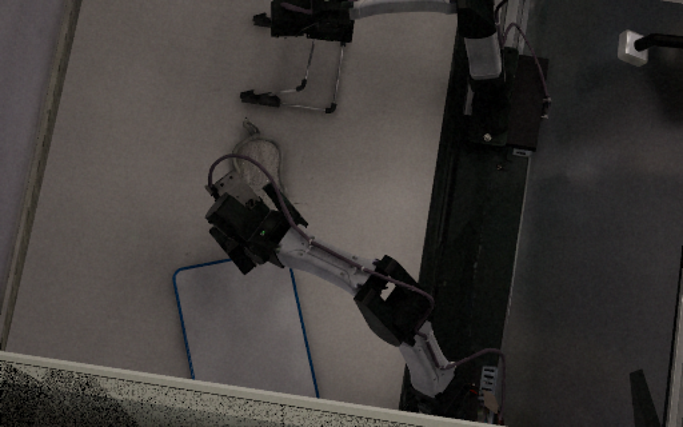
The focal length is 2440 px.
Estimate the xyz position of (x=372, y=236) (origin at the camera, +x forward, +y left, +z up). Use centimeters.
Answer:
(434.5, -5.6, -4.2)

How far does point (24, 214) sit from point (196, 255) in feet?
1.059

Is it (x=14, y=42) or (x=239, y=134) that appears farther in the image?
(x=239, y=134)

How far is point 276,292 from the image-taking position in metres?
4.298

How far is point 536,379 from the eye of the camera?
167.63 inches

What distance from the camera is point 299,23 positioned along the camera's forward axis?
160.07 inches

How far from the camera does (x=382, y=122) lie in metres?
4.425

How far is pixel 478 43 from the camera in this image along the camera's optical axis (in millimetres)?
4163

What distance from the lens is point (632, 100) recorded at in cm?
445.3

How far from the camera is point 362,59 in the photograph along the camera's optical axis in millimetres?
4469

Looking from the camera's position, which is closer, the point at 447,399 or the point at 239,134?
the point at 447,399

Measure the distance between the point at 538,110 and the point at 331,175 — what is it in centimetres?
39.5

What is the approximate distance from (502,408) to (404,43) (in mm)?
726

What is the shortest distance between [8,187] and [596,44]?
1.113 metres

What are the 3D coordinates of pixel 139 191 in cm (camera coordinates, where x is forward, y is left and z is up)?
(436.6, 36.2, 3.9)

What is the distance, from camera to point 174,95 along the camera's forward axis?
443.5cm
